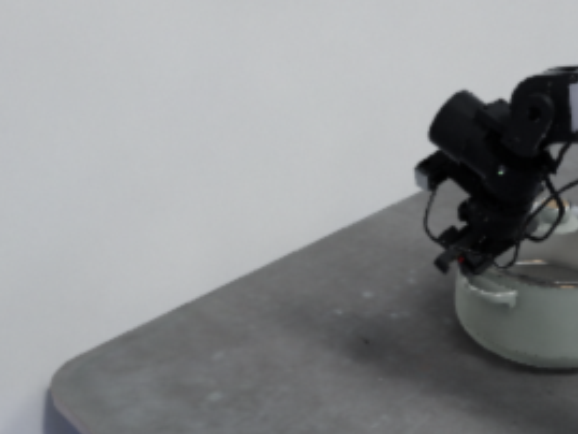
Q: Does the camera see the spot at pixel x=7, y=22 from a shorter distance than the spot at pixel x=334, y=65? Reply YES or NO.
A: YES.
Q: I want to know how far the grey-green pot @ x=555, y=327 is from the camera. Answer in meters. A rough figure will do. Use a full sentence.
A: Relative to the camera, the grey-green pot @ x=555, y=327 sits at a depth of 0.78 m.
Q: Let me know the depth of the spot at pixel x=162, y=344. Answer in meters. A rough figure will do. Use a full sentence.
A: In camera coordinates, the spot at pixel x=162, y=344 has a depth of 0.97 m.
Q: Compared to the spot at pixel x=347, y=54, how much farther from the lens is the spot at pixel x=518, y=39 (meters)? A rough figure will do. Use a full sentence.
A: From the viewpoint, the spot at pixel x=518, y=39 is farther than the spot at pixel x=347, y=54 by approximately 0.35 m.
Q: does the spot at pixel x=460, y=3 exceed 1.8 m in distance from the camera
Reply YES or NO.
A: NO.
